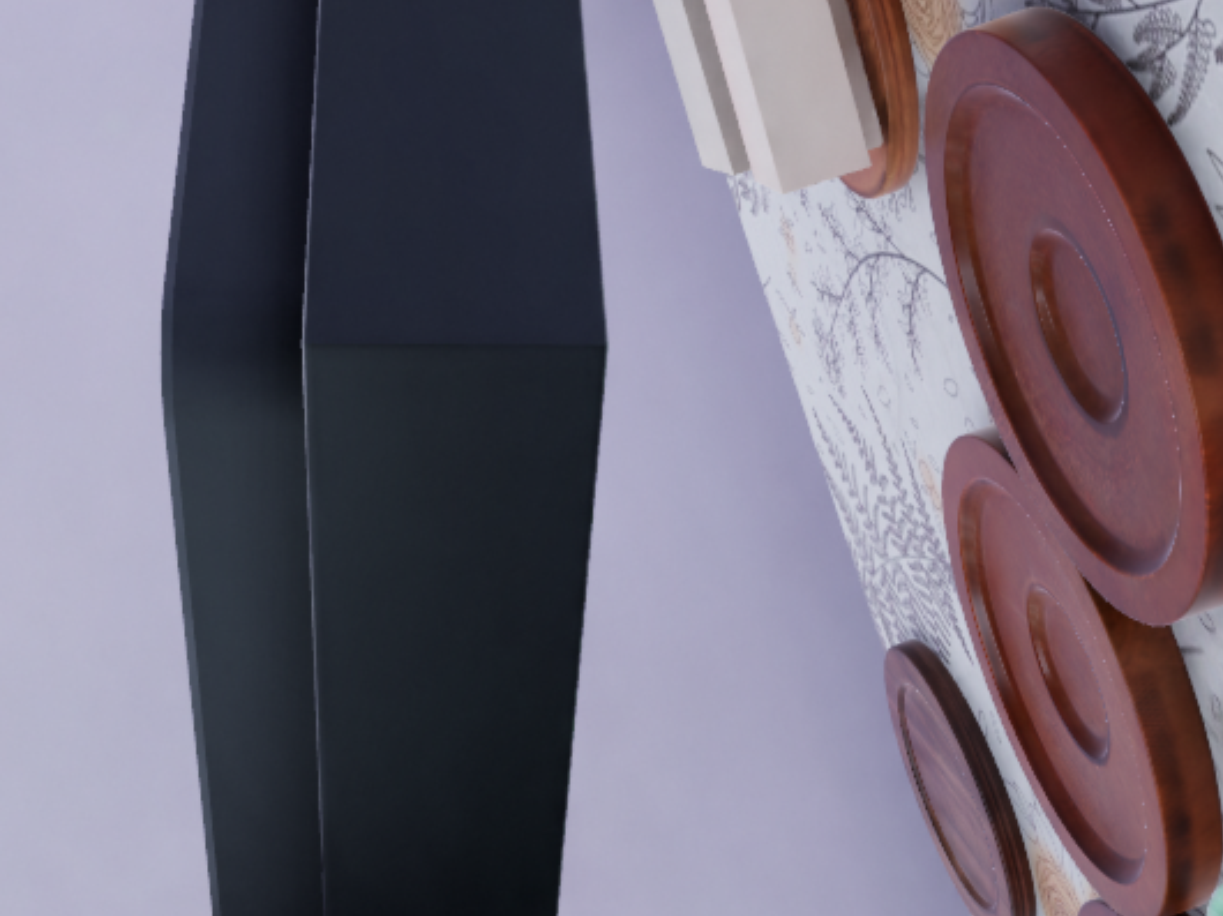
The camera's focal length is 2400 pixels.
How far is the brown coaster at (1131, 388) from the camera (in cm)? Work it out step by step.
Actual span ≈ 10.4 cm
Opposite edges: (1001, 16), (1200, 613)
Apparent span = √((1200 − 1001)² + (613 − 16)²) = 629 px
Depth = focal length × actual span ÷ apparent span = 2400 × 10.4 ÷ 629 = 39.7 cm
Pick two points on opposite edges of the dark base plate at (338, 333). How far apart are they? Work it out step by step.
Actual span ≈ 1.4 cm
Opposite edges: (182, 599), (586, 599)
Apparent span = 586 − 182 = 404 px
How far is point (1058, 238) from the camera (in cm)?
42.1
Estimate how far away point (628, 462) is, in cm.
78.2
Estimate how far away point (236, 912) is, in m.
0.099
